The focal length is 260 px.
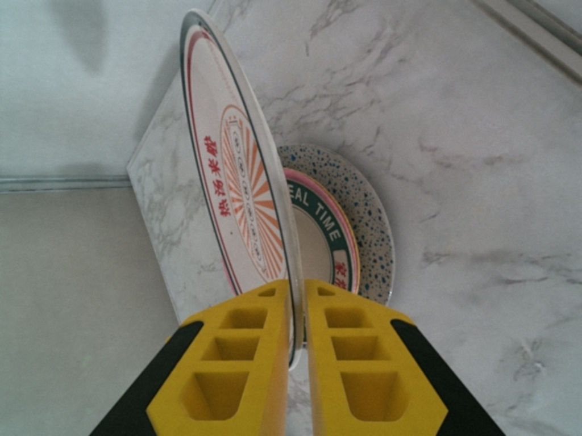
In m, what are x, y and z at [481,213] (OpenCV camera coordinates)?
(0.160, -0.004, 0.221)

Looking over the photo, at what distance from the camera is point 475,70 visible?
0.21 meters

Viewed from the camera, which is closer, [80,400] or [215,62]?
[215,62]

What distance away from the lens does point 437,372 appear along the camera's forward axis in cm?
4.9

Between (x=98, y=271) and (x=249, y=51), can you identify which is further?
(x=98, y=271)

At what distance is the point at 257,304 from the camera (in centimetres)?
7.5

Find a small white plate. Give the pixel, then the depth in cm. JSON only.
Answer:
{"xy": [231, 167], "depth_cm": 17.2}

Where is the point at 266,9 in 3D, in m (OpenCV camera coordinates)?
(-0.030, -0.263, 0.332)

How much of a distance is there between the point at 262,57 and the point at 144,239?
0.56m

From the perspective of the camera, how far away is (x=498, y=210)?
0.702 feet

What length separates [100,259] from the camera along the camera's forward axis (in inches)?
23.97

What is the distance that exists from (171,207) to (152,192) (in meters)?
0.09

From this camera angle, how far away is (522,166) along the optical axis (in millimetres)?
202

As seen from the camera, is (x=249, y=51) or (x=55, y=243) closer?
(x=249, y=51)

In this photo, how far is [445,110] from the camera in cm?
22.8

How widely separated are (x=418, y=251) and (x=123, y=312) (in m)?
0.63

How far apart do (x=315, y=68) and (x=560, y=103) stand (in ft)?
0.71

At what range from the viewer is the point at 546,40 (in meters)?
0.11
